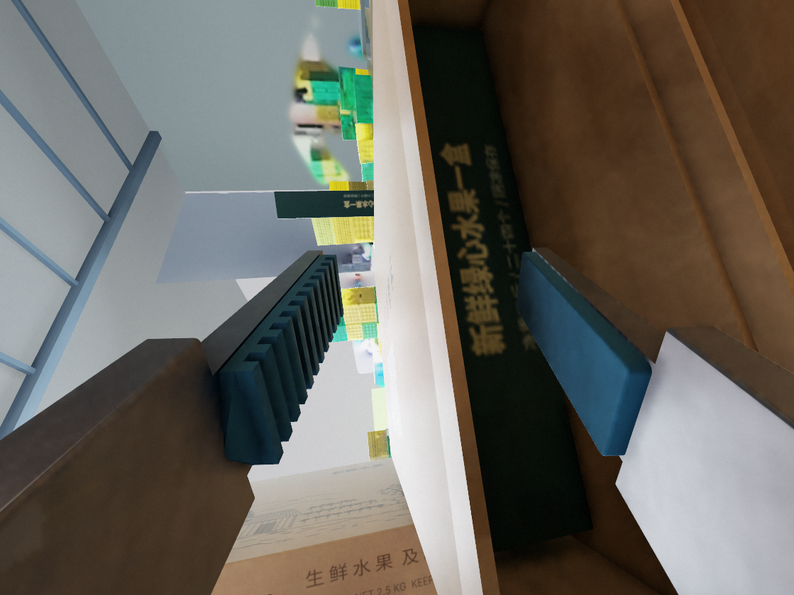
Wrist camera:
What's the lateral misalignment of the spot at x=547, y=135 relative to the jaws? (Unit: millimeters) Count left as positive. -58
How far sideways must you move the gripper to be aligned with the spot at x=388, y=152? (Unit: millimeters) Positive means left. 19
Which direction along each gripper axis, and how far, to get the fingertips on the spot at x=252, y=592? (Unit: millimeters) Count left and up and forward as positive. (158, -332, 89)
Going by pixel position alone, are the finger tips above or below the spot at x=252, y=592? above
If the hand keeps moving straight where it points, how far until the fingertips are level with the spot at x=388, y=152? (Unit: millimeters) 120
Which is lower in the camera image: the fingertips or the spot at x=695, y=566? the spot at x=695, y=566
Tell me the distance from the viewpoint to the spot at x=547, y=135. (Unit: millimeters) 161
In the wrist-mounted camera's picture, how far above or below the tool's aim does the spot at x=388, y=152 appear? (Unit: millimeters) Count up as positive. 27
